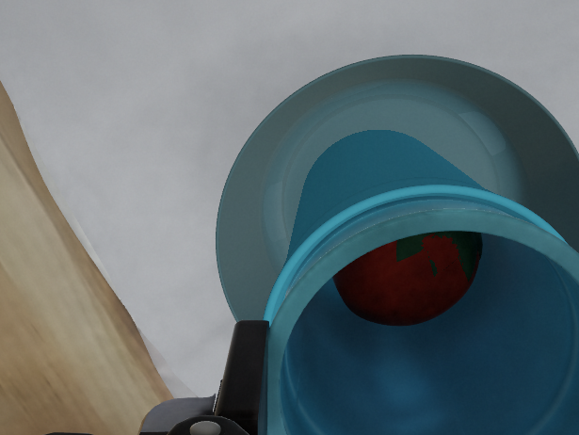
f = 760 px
depth from camera for the blue cup at pixel column 357, row 166
Roughly 8.2 in.
depth from camera for the point at column 454, row 216
Roughly 5.6 in.
depth from camera for the point at column 163, row 151
Roughly 11.1 in.
